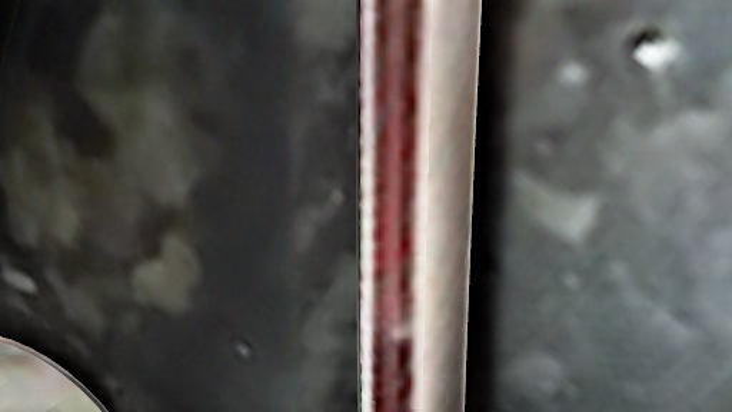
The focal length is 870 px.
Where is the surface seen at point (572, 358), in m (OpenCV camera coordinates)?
(0.025, 0.019, 0.106)

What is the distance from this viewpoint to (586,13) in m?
0.091

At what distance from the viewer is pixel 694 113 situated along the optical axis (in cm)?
8.9

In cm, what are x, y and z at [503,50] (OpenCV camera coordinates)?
(1.5, -1.7, 9.6)

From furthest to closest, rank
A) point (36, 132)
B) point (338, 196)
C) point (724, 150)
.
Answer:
point (36, 132), point (338, 196), point (724, 150)

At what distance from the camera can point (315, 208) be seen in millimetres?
116

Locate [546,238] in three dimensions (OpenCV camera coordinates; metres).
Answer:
(0.021, 0.004, 0.102)

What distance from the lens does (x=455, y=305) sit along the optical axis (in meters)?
0.099

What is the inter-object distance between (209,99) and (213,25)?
0.034 ft

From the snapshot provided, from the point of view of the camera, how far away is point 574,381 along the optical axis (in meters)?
0.107

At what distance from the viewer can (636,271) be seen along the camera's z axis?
98 mm

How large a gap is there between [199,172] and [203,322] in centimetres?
2.5

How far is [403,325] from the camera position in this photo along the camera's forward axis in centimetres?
9.8

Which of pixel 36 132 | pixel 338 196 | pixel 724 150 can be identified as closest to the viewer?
pixel 724 150

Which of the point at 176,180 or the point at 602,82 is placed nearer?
the point at 602,82

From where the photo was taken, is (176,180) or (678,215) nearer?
(678,215)

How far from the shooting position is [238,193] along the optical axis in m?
0.121

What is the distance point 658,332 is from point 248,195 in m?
0.056

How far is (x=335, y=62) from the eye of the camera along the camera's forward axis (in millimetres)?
106

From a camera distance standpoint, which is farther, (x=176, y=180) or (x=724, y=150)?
(x=176, y=180)

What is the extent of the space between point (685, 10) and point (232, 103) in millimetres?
58

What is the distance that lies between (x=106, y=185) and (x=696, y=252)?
85 millimetres
